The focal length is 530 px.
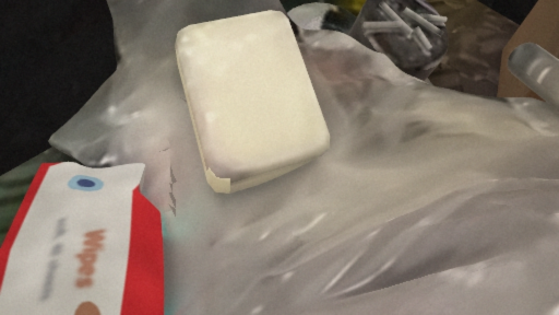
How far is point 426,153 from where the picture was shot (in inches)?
12.10

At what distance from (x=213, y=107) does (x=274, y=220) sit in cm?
8.1

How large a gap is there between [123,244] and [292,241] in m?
0.098

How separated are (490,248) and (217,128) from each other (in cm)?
18.2

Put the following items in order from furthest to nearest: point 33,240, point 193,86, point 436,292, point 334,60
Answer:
1. point 334,60
2. point 193,86
3. point 33,240
4. point 436,292

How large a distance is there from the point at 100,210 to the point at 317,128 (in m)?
0.142

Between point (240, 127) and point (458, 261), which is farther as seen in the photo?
point (240, 127)

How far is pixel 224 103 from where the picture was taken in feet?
1.115

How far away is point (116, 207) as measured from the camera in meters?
0.326

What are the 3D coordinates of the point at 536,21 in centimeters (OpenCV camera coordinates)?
(19.7, -10.4, 40.6)

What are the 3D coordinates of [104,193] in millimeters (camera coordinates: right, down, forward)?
(-110, 22, 335)

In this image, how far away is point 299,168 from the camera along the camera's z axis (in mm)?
337

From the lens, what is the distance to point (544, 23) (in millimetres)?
389

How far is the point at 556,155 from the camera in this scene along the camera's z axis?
26.4 centimetres

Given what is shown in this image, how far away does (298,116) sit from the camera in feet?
1.118

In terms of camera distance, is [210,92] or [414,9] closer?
[210,92]

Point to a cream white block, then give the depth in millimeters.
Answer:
[270,83], 350 millimeters

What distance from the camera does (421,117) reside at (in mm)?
324
